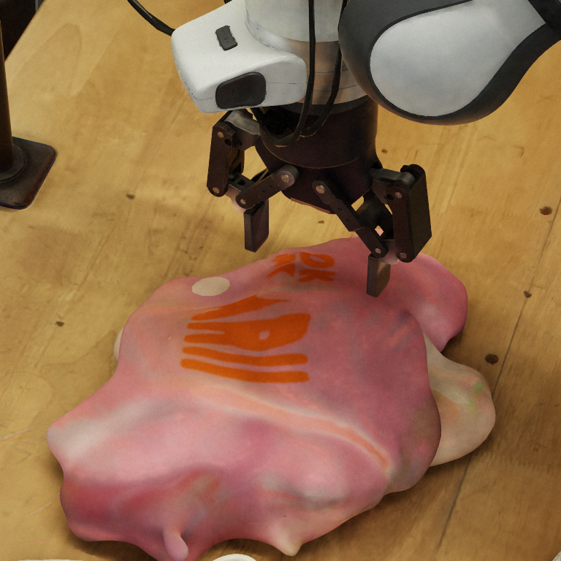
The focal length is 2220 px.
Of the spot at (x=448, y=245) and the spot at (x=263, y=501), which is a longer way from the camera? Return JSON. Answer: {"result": "spot at (x=448, y=245)"}
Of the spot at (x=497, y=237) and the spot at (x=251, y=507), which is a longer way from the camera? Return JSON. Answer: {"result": "spot at (x=497, y=237)"}
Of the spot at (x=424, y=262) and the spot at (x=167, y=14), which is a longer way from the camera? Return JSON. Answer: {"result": "spot at (x=167, y=14)"}
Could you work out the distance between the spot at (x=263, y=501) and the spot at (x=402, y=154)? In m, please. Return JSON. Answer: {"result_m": 0.39}
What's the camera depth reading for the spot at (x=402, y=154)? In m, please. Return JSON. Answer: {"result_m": 1.68}
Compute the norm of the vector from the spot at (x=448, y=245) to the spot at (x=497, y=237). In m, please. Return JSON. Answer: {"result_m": 0.04}
